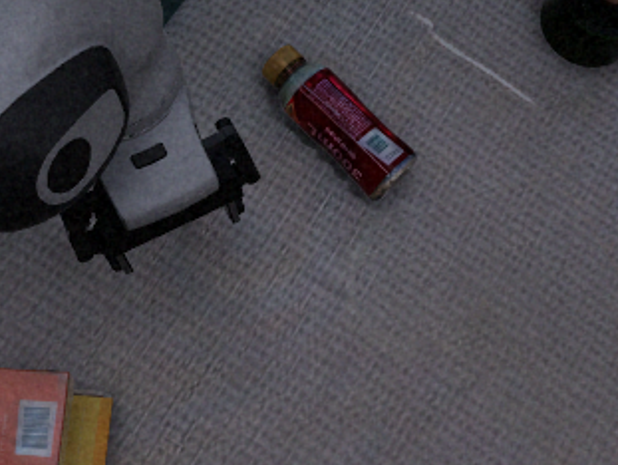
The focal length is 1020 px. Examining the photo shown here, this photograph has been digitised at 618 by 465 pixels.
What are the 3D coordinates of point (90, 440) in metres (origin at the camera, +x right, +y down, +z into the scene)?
(-0.180, 0.171, 0.845)

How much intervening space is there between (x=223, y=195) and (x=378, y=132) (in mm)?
301

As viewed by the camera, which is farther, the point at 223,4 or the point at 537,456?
the point at 223,4

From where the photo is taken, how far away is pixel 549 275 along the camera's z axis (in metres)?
0.96

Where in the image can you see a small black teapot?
(595, 50)

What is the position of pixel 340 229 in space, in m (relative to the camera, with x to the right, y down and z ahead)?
(0.030, -0.003, 0.943)

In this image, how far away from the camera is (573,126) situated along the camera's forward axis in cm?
100.7

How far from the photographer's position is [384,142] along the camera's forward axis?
0.91 meters

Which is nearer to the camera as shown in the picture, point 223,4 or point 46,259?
point 46,259

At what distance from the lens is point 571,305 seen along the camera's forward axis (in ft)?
3.12

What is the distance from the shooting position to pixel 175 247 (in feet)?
3.01

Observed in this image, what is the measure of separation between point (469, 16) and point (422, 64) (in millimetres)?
77

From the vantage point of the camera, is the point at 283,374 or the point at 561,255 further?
the point at 561,255

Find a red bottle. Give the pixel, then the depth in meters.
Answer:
(370, 150), 0.909 meters

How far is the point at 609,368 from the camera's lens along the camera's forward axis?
93.8cm

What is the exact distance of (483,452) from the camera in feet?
2.95

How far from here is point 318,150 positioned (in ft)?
3.16

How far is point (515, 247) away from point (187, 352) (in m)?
0.32

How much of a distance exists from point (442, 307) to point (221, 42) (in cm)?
33.0
